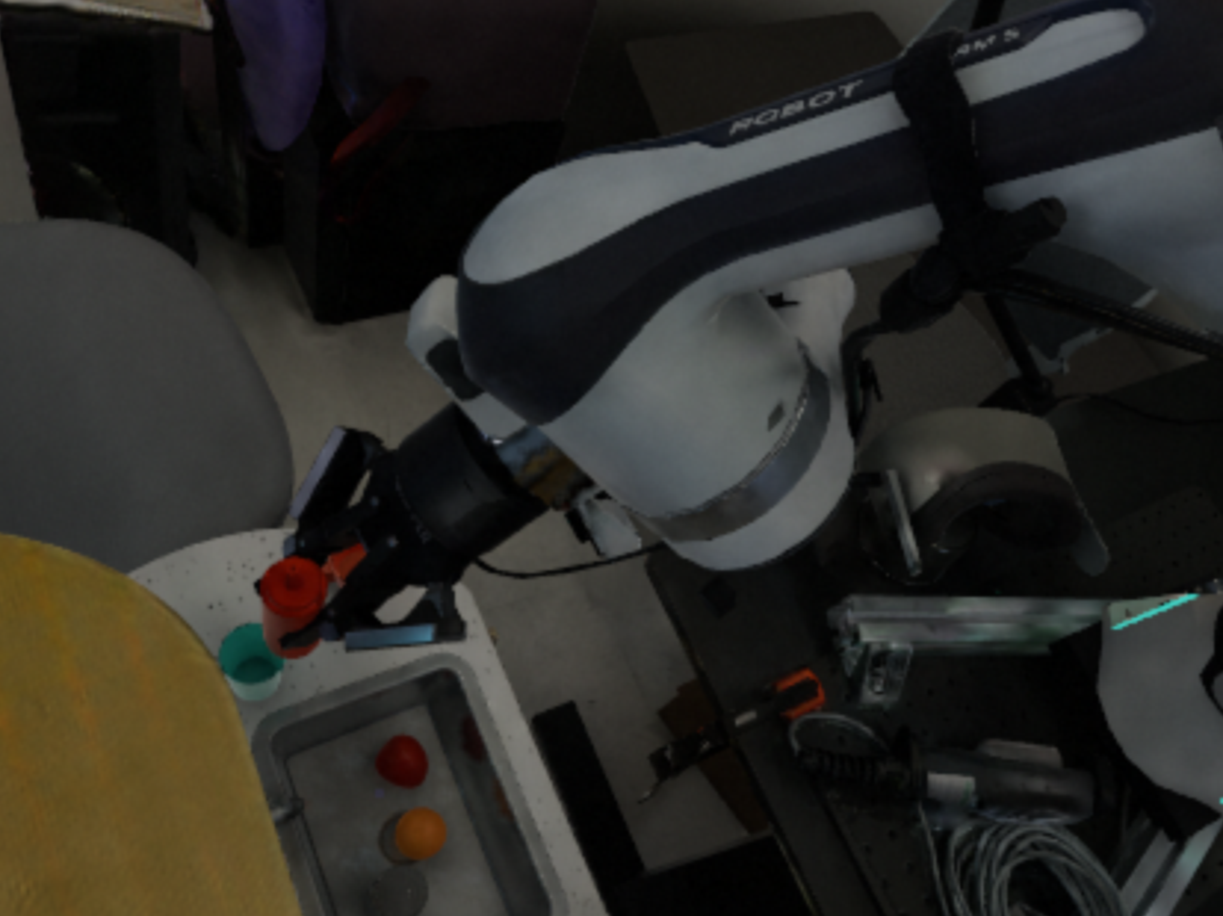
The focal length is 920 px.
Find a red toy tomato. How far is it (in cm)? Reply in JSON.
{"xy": [400, 757], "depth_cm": 78.4}
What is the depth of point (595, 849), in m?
1.26
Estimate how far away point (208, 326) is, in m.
1.00
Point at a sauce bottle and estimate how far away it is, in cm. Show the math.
Pixel: (290, 586)
Edges: (262, 607), (324, 607)
Span in pixels = 324 - 262 = 62 px
Actual span ≈ 3.1 cm
Depth = focal length * actual span / span in pixels = 920 * 3.1 / 62 = 46.0 cm
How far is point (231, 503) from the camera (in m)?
0.91
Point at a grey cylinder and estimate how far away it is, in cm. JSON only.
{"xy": [388, 908], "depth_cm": 71.0}
